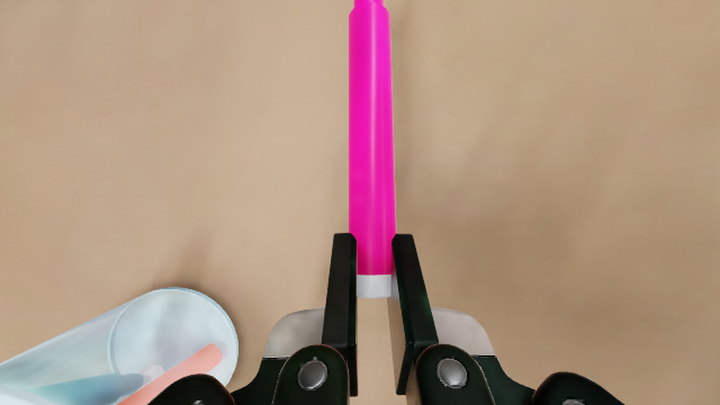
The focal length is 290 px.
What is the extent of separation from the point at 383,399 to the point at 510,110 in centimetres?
20.7

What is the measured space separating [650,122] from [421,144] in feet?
0.48

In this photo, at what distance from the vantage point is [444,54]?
17.9 cm

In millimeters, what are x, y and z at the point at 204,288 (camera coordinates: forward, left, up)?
(186, 101, -56)

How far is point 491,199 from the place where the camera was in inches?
7.26

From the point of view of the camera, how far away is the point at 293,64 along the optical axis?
0.18m

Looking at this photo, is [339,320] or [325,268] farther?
[325,268]

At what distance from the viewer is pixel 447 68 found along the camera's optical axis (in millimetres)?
180

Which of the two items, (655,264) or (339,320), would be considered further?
(655,264)

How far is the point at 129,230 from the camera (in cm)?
18.3

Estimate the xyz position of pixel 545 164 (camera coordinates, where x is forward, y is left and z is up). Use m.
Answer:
(0.183, -0.119, 0.024)

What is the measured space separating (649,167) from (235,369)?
11.84 inches

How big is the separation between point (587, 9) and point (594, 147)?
0.09 meters

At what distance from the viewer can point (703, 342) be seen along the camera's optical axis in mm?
191

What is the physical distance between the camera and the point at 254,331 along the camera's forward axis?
7.38 inches

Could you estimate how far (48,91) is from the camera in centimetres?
17.8

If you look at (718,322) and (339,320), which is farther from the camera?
(718,322)

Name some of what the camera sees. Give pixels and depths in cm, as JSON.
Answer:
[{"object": "magenta felt pen", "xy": [377, 201], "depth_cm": 8.3}]
